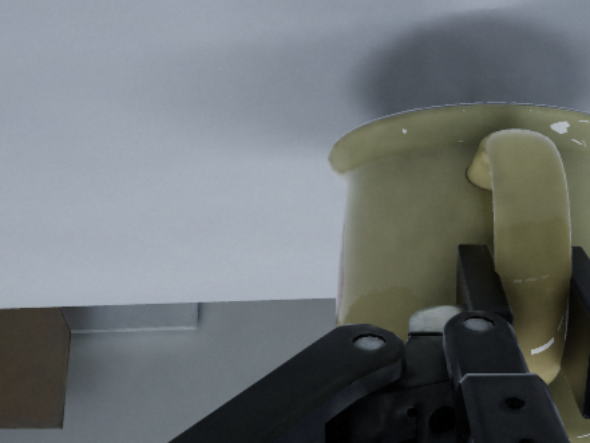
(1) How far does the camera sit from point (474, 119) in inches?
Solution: 7.4 inches.
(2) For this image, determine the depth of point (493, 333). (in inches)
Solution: 4.8 inches.
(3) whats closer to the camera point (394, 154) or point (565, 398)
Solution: Point (565, 398).
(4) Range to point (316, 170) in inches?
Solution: 12.3 inches.
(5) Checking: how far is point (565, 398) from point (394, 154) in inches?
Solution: 3.0 inches.
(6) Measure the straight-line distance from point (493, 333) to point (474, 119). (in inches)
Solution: 3.2 inches.
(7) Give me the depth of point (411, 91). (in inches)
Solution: 9.5 inches.
